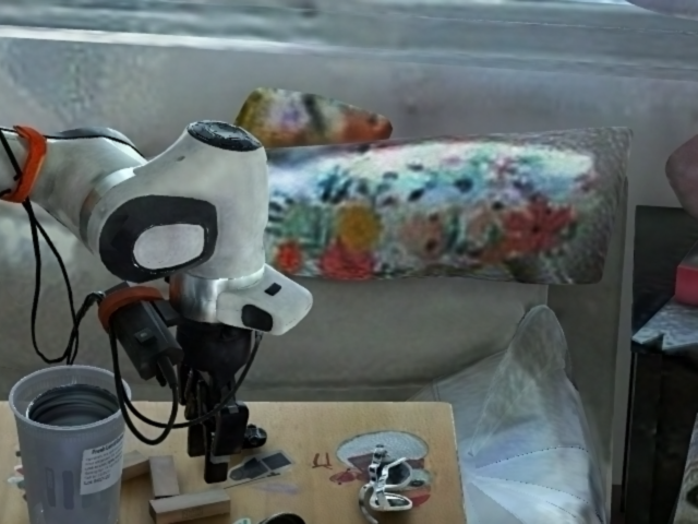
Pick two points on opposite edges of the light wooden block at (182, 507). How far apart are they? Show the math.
Actual span ≈ 8.0 cm
Edges: (149, 513), (229, 499)
Span in pixels = √((229 - 149)² + (513 - 499)²) = 81 px
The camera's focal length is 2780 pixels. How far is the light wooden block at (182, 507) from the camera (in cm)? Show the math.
Distance = focal length × actual span / span in pixels = 2780 × 8.0 / 81 = 274.6 cm
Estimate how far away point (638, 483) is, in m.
3.988
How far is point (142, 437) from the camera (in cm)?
251.8
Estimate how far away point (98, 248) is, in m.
2.489
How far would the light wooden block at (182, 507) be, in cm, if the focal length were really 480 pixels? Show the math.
Distance = focal length × actual span / span in pixels = 480 × 8.0 / 81 = 47.4 cm
